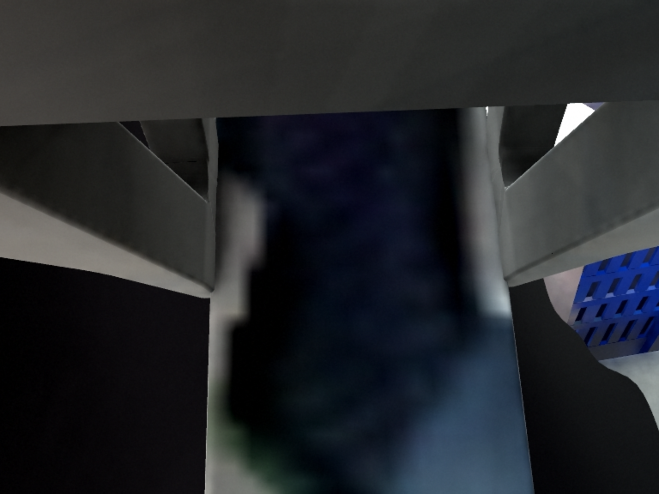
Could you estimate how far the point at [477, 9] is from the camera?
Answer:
Depth: 4.5cm.
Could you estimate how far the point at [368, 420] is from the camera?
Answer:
Depth: 11.0cm.
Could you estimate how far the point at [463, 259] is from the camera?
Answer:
Depth: 11.9cm.
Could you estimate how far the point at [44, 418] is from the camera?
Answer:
Depth: 32.7cm.
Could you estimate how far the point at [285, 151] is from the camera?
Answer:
Depth: 12.7cm.
